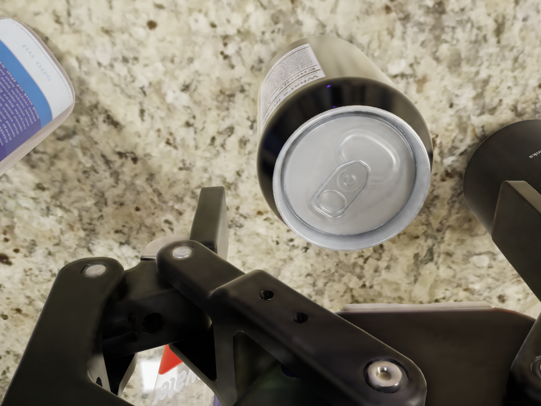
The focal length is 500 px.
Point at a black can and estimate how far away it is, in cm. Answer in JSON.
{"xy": [364, 190], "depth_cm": 17.7}
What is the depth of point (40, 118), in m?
0.23
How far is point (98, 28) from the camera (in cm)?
26.6
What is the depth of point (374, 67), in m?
0.20
